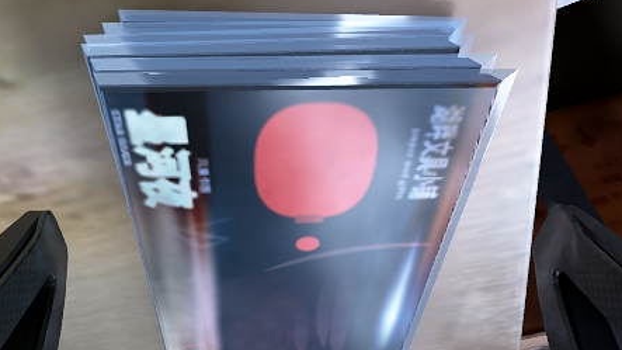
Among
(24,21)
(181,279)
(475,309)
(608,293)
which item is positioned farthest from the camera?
(475,309)

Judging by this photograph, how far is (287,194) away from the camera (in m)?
0.116

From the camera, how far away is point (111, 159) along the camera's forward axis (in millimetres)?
147

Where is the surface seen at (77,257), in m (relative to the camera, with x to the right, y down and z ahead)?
(-0.080, 0.029, 0.178)

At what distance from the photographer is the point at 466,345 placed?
0.239m

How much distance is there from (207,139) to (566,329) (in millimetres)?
75

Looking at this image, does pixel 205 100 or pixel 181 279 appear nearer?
pixel 205 100

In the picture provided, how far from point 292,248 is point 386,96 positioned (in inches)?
1.89

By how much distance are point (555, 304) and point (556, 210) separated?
1.8 centimetres

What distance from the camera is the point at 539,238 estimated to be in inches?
4.42

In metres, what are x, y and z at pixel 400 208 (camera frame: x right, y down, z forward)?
(0.020, 0.008, 0.123)

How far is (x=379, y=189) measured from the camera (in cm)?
11.7

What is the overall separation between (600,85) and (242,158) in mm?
1142

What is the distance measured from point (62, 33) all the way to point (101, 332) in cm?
14.0

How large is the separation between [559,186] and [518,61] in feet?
2.329

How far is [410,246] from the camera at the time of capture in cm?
13.3

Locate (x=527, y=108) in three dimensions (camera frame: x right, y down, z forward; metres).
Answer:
(0.057, -0.018, 0.145)

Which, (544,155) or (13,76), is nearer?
(13,76)

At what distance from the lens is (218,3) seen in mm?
116

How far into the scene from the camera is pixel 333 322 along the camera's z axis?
0.157 metres

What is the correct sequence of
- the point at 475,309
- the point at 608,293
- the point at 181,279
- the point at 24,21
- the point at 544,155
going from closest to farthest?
the point at 608,293 → the point at 24,21 → the point at 181,279 → the point at 475,309 → the point at 544,155

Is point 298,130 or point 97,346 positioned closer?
point 298,130

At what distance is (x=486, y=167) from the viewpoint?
0.160m
